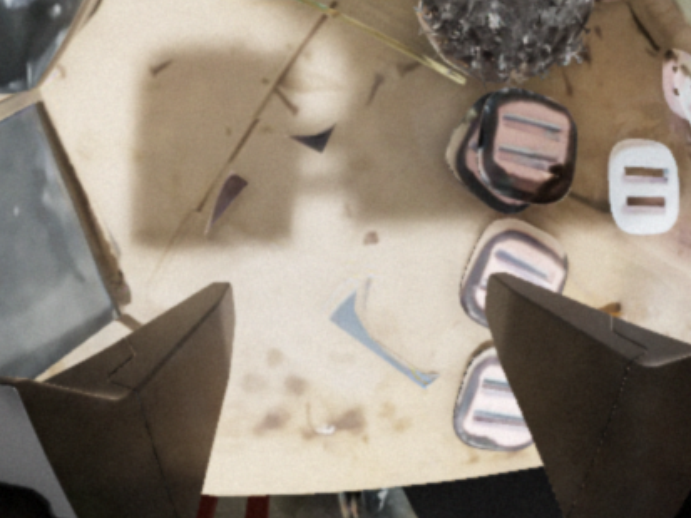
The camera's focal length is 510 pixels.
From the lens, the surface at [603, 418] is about 2.8 inches away.
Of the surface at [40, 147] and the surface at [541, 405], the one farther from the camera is the surface at [40, 147].
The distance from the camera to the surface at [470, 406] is 7.7 inches.
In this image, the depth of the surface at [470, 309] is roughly 7.7 inches.
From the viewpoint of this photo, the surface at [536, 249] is 7.8 inches away.
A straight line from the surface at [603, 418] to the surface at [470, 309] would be 4.9 inches long.
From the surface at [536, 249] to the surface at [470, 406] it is 2.7 inches.
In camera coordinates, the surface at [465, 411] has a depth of 7.7 inches.
